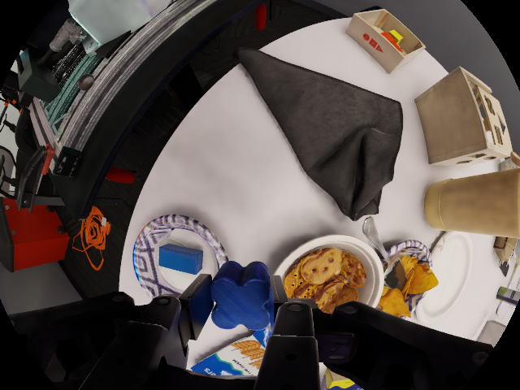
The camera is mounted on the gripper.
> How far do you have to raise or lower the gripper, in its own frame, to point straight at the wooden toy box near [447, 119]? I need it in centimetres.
up 18.7 cm
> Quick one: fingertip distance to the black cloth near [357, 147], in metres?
0.225 m
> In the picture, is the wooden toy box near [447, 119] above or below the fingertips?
above
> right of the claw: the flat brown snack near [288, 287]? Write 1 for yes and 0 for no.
1
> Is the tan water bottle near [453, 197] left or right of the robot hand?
right
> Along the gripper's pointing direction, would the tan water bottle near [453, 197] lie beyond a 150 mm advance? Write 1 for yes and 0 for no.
0
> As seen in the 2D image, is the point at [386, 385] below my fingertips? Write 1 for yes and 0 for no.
1
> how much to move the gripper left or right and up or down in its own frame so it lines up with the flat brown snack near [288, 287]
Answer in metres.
right 0.050 m / down 0.063 m
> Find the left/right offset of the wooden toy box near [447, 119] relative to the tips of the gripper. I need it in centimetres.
right 32.8 cm
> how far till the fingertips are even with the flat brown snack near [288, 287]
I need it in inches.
5.5 in
